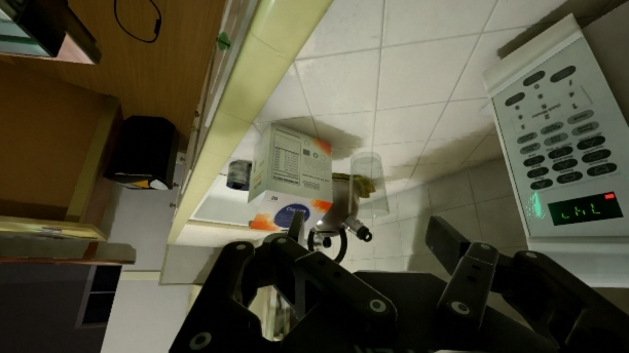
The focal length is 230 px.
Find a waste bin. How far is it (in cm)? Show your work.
Location: (152, 150)
Opposite edges: (136, 189), (147, 116)
Apparent span = √((147 - 136)² + (189 - 116)²) = 74 px
Physical span ≈ 57.1 cm
Depth = focal length · physical span / apparent span = 230 · 57.1 / 74 = 177.5 cm
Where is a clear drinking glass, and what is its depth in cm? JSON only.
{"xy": [373, 205], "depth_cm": 44.9}
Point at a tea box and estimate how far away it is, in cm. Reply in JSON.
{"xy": [285, 170], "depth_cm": 39.4}
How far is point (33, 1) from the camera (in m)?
0.24
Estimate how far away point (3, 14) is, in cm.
21.9
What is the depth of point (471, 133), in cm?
43.7
